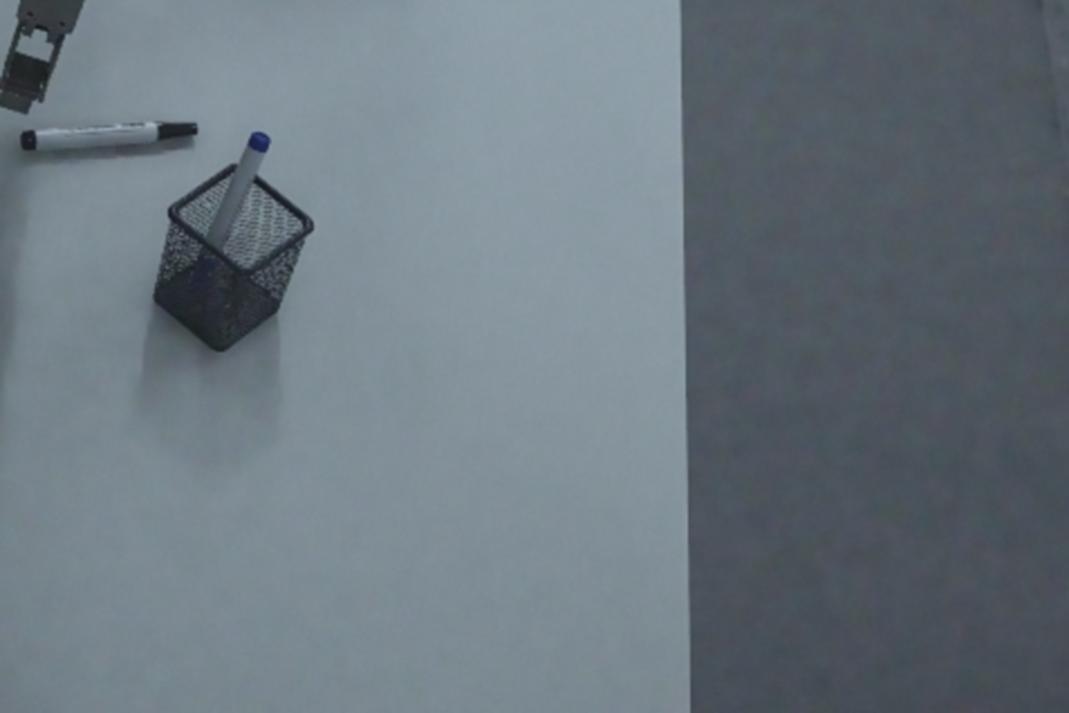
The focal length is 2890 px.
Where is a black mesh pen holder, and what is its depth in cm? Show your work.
Position in the image: (243, 299)
Endpoints: (174, 320), (277, 191)
Apparent size = √((277 − 174)² + (320 − 191)²) = 165 px
True size ≈ 11.9 cm
Distance from the camera = focal length × true size ÷ apparent size = 2890 × 11.9 ÷ 165 = 208.4 cm
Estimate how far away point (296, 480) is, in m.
1.983
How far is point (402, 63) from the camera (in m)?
2.295
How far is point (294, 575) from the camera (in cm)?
192.8
